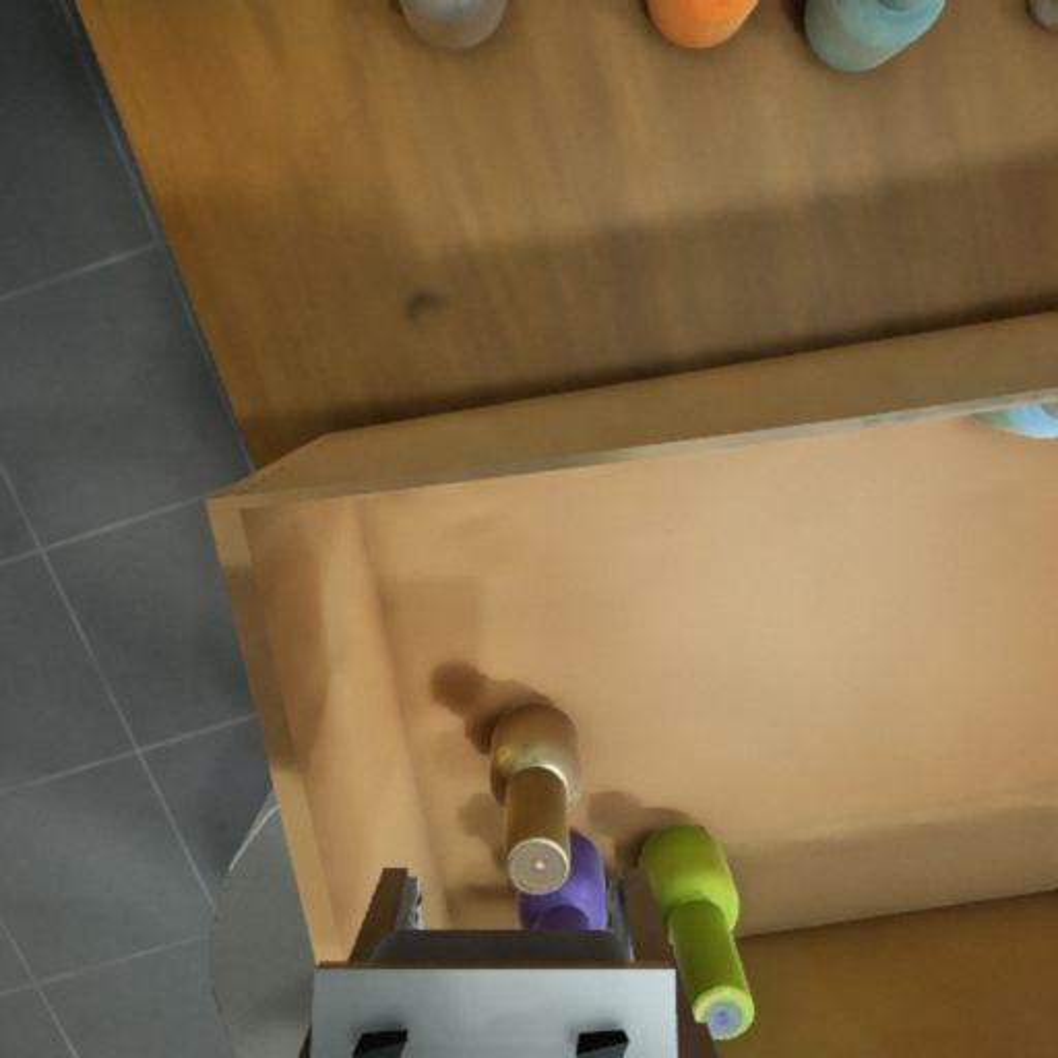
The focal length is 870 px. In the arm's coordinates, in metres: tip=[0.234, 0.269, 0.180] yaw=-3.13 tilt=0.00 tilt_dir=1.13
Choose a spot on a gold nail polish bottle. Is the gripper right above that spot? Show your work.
Gold nail polish bottle: at (521, 724)
Where the gripper would land: (522, 619)
Error right in the picture ≈ 0.001 m
Error up in the picture ≈ -0.031 m
Picture right, in the arm's axes = (cos(yaw), sin(yaw)) = (cos(-3.13), sin(-3.13)) = (-1.000, -0.012)
Picture up, in the arm's axes = (-sin(yaw), cos(yaw)) = (0.012, -1.000)
Move = error right · picture right + error up · picture up = 0.001 · (-1.000, -0.012) + (-0.031) · (0.012, -1.000) = (-0.001, 0.031) m
Goal = tip + move = (0.234, 0.269) + (-0.001, 0.031) = (0.233, 0.300) m
Length of the move = √((-0.001)² + 0.031²) = 0.031 m
Lined up (within 0.02 m)? 0.031 ≥ 0.02, so no
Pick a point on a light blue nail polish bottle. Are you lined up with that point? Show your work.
Light blue nail polish bottle: at (848, 29)
Where the gripper would land: (522, 619)
Error right in the picture ≈ 0.091 m
Error up in the picture ≈ 0.179 m
Picture right, in the arm's axes = (cos(yaw), sin(yaw)) = (cos(-3.13), sin(-3.13)) = (-1.000, -0.012)
Picture up, in the arm's axes = (-sin(yaw), cos(yaw)) = (0.012, -1.000)
Move = error right · picture right + error up · picture up = 0.091 · (-1.000, -0.012) + 0.179 · (0.012, -1.000) = (-0.089, -0.180) m
Goal = tip + move = (0.234, 0.269) + (-0.089, -0.180) = (0.145, 0.089) m
Length of the move = √((-0.089)² + (-0.180)²) = 0.201 m
Lined up (within 0.02 m)? 0.201 ≥ 0.02, so no
